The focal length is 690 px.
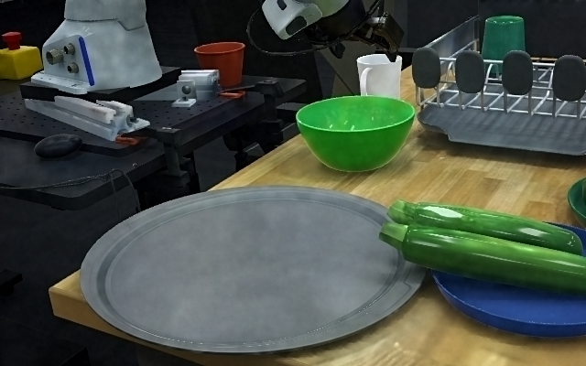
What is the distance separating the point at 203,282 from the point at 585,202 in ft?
1.341

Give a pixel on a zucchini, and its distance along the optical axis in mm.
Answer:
(461,245), 601 mm

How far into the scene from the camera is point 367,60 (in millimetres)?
1161

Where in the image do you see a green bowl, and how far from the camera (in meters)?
[359, 127], 0.988 meters

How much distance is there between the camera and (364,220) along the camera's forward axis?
0.766 meters

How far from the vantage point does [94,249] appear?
731 mm

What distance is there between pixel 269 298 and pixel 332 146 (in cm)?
28.8

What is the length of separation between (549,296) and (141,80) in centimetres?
71.8

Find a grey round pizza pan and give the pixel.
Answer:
(214, 249)

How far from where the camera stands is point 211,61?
4.171ft

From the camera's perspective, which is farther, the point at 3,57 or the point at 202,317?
the point at 3,57

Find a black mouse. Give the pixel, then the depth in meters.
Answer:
(55,147), 0.974 meters

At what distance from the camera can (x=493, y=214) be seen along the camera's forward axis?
0.637m

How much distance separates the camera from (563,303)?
1.933 feet

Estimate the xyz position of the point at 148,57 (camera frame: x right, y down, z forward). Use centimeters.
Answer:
(-23.0, -20.1, 110.1)

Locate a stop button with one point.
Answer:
(30, 59)

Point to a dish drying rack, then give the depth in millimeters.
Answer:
(554,110), 874 millimeters

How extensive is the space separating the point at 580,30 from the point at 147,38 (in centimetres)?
69.9

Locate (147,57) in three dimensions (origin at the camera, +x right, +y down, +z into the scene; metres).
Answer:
(-0.231, -0.200, 1.099)

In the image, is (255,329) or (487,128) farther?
(487,128)

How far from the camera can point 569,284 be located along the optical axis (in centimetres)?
58.3

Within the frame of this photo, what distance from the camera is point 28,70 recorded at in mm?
1494
